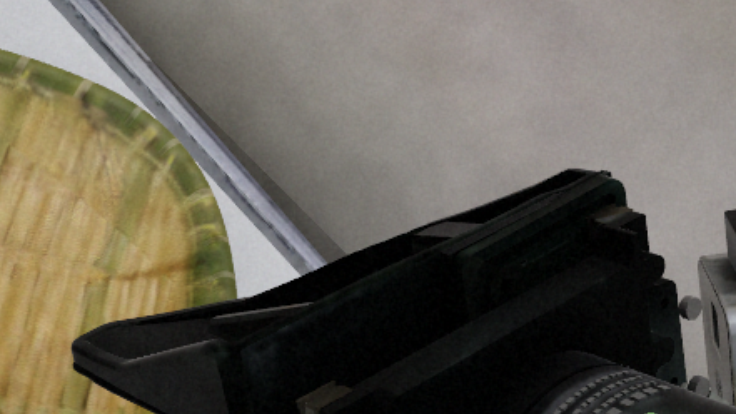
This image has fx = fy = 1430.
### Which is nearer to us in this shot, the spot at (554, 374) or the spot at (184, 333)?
the spot at (554, 374)

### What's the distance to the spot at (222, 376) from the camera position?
270 mm

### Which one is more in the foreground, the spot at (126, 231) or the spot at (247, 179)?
the spot at (126, 231)

